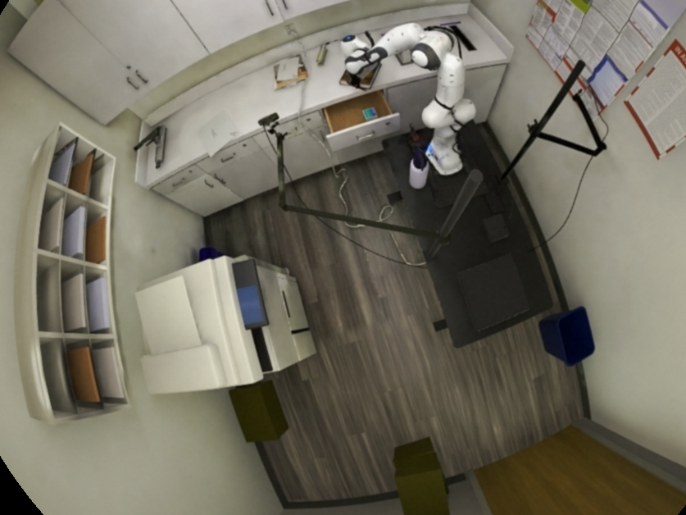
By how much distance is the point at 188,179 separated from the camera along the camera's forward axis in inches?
72.98

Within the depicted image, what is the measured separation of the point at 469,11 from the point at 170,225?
9.244 feet

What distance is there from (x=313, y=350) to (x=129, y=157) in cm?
194.1

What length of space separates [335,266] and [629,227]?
1994 mm

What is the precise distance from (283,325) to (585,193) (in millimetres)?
1972

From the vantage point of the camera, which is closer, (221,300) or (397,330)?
(221,300)

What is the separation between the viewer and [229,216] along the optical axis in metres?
2.54

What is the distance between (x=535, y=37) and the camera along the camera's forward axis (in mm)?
1040

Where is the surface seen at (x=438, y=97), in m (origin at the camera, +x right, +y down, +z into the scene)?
(0.388, -0.653, 1.018)

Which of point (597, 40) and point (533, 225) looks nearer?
point (597, 40)

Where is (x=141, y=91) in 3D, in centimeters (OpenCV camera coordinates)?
(-123.1, -95.1, 124.8)

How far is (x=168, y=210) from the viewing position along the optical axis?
1.99m

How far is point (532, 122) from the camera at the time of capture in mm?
1501

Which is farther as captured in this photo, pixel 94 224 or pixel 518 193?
pixel 518 193

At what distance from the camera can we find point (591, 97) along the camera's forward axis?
2.920 feet

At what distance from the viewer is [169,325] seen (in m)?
1.17

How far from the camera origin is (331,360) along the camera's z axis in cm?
214.7
